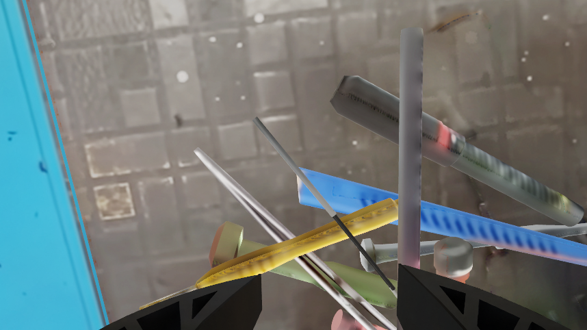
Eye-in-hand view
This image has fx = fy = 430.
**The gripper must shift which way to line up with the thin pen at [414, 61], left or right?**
Right.

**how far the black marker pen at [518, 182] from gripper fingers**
10.0 centimeters.

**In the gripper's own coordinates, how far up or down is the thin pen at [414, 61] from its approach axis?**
6.4 centimeters up.

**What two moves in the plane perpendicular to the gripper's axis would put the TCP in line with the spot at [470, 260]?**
5.6 centimeters right, then 1.2 centimeters down.

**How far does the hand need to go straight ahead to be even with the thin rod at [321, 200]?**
4.8 centimeters.

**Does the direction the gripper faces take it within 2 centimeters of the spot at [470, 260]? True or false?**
False.

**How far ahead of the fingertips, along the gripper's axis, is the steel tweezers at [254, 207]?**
6.0 centimeters.

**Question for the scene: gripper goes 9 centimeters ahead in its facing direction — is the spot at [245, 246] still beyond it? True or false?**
False.

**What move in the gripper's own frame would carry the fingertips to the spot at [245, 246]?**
3.3 centimeters left, then 1.1 centimeters down, then 5.8 centimeters forward.

